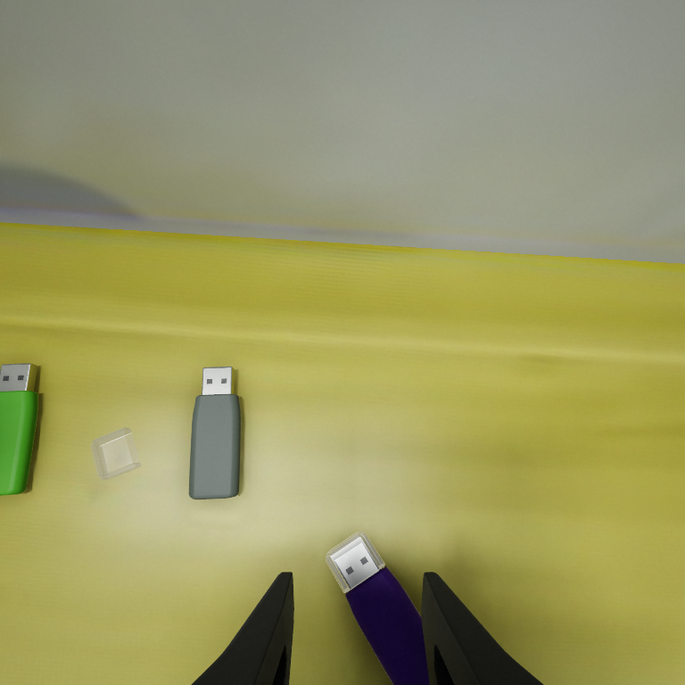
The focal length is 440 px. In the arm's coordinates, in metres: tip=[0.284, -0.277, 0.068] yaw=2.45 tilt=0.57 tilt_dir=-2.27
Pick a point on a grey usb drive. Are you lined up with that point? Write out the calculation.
Grey usb drive: pixel (211, 466)
Spot straight below the gripper: (351, 555)
Gap right in the picture ~ -0.053 m
Gap up in the picture ~ 0.030 m
Picture right, in the arm's axes = (cos(yaw), sin(yaw)) = (cos(2.45), sin(2.45)) = (-0.770, 0.638)
Picture up, in the arm's axes = (-sin(yaw), cos(yaw)) = (-0.638, -0.770)
Move = gap right * picture right + gap up * picture up = -0.053 * (-0.770, 0.638) + 0.030 * (-0.638, -0.770) = (0.022, -0.057) m
Goal = tip + move = (0.284, -0.277) + (0.022, -0.057) = (0.306, -0.334) m
Length of the move = sqrt(0.022**2 + (-0.057)**2) = 0.061 m
Lined up (within 0.02 m)? 0.061 >= 0.02, so no
